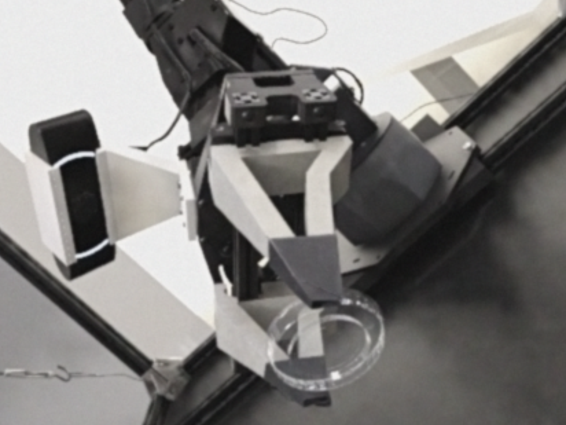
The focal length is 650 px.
- From where the camera is, is the spot at pixel (379, 204) the more distant one compared to the cup lid near (344, 352)? Return JSON.
- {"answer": true}
- Tell me the distance from the viewpoint to the spot at pixel (132, 10). I need it in centimeters. Return JSON.
- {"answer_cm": 47.5}
- Who is nearer to the camera, the spot at pixel (95, 314) or the spot at pixel (238, 325)? Return JSON.
- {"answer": "spot at pixel (238, 325)"}
- Find the distance between the spot at pixel (443, 403) and the camera. I need it in centimeters. Return JSON.
- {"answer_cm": 45.2}
- depth of the spot at pixel (245, 341)
I need it in centimeters. Return JSON.
- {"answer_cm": 29.3}
- How far is the spot at pixel (249, 110) from me, looking through this camera in centimeters? Return JSON.
- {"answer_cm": 25.9}
